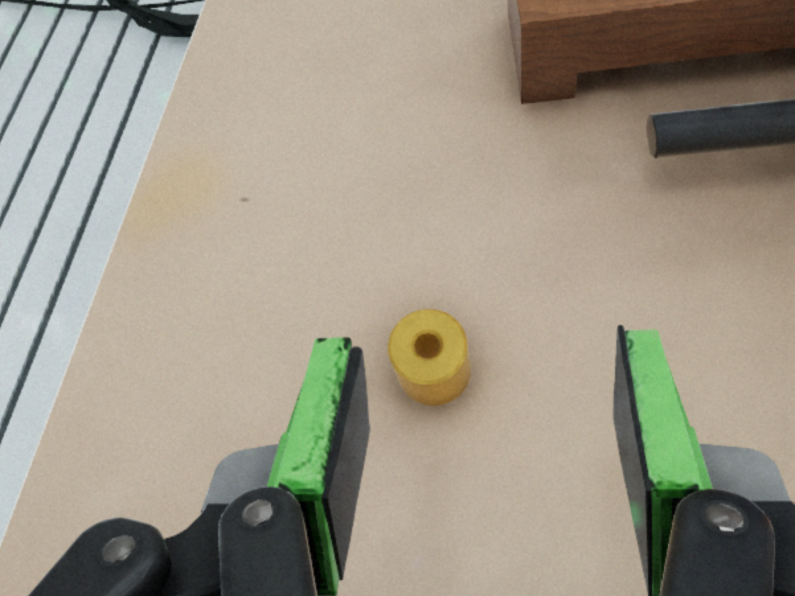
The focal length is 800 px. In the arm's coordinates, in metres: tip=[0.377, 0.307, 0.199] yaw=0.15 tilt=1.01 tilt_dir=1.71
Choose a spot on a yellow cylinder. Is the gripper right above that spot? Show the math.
Yellow cylinder: pixel (422, 378)
Going straight down, the gripper lands at: (503, 498)
Offset right in the picture ≈ -0.024 m
Offset up in the picture ≈ 0.031 m
Picture right, in the arm's axes = (cos(yaw), sin(yaw)) = (cos(0.15), sin(0.15)) = (0.989, 0.149)
Picture up, in the arm's axes = (-sin(yaw), cos(yaw)) = (-0.149, 0.989)
Move = offset right * picture right + offset up * picture up = -0.024 * (0.989, 0.149) + 0.031 * (-0.149, 0.989) = (-0.028, 0.027) m
New position = tip + move = (0.377, 0.307) + (-0.028, 0.027) = (0.349, 0.334) m
Length of the move = sqrt((-0.028)^2 + 0.027^2) = 0.039 m
Lined up (within 0.02 m)? 0.039 >= 0.02, so no
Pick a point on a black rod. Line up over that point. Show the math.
Black rod: pixel (663, 130)
Going straight down, the gripper lands at: (503, 498)
Offset right in the picture ≈ 0.060 m
Offset up in the picture ≈ 0.111 m
Picture right, in the arm's axes = (cos(yaw), sin(yaw)) = (cos(0.15), sin(0.15)) = (0.989, 0.149)
Picture up, in the arm's axes = (-sin(yaw), cos(yaw)) = (-0.149, 0.989)
Move = offset right * picture right + offset up * picture up = 0.060 * (0.989, 0.149) + 0.111 * (-0.149, 0.989) = (0.043, 0.119) m
New position = tip + move = (0.377, 0.307) + (0.043, 0.119) = (0.420, 0.426) m
Length of the move = sqrt(0.043^2 + 0.119^2) = 0.127 m
Lined up before moving (within 0.02 m)? 0.127 >= 0.02, so no
